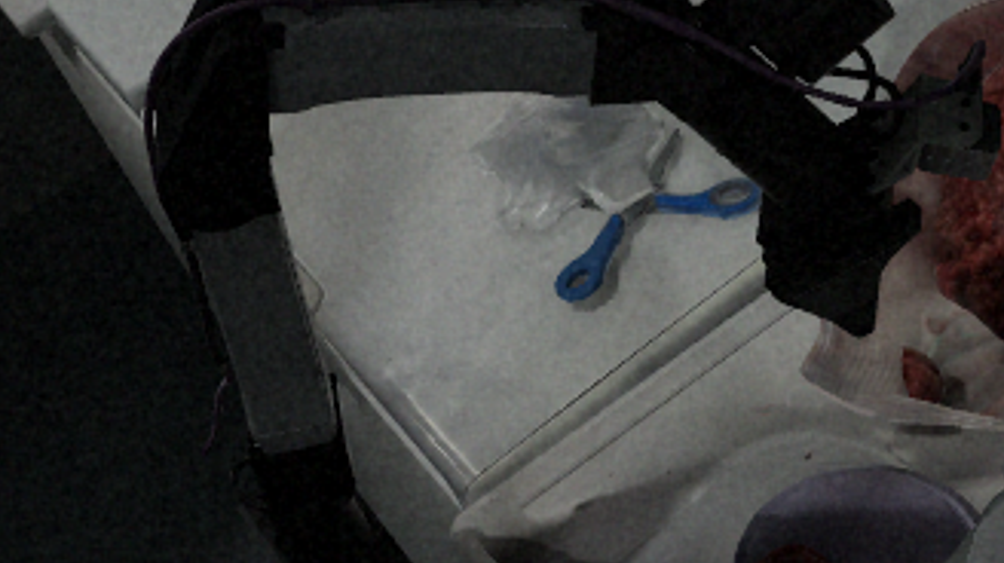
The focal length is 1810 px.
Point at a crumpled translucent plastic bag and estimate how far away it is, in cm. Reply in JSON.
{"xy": [521, 145], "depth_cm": 150.5}
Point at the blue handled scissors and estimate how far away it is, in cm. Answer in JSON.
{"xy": [702, 200], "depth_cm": 143.8}
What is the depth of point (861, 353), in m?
1.159
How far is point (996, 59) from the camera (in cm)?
119.0
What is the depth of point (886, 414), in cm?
110.2
